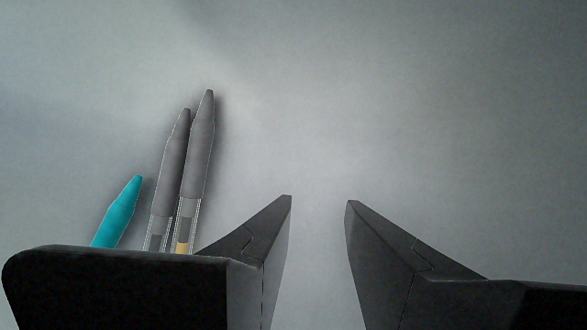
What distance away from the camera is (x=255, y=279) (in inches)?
1.96

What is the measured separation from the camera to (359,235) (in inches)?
3.39

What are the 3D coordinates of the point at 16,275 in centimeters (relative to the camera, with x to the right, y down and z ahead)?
(-3.5, 1.4, 3.4)

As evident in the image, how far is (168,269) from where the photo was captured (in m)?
0.033

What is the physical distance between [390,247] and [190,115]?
12.0 centimetres

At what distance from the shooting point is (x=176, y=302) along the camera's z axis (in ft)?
0.114

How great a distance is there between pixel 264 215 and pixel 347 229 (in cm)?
3.6

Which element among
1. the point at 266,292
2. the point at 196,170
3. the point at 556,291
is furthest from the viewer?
the point at 196,170

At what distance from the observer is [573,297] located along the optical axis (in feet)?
0.107

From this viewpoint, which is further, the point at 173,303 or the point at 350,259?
the point at 350,259

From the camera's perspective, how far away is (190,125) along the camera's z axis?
0.475ft

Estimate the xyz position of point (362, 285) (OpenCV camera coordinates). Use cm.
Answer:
(2.1, 3.7, 8.3)

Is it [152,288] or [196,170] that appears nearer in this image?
[152,288]

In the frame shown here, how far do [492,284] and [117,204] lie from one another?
157 mm

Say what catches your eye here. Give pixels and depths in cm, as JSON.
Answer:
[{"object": "teal pen grip", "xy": [121, 214], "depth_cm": 14.0}, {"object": "grey pen grip", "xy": [161, 205], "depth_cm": 13.8}]

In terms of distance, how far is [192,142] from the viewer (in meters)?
0.139

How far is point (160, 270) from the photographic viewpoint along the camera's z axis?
33 millimetres
